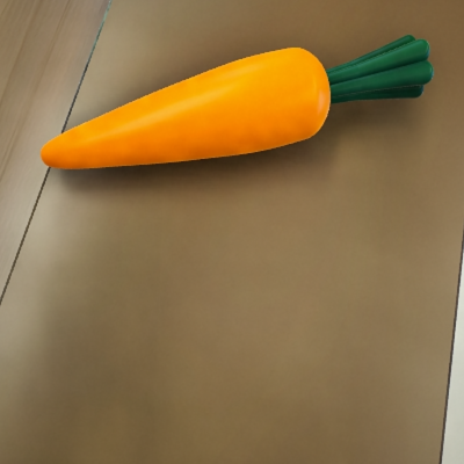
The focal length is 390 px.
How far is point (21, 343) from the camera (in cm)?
12.7
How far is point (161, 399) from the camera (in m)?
0.123
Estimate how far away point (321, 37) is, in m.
0.153
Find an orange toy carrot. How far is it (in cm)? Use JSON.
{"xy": [168, 124], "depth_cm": 11.9}
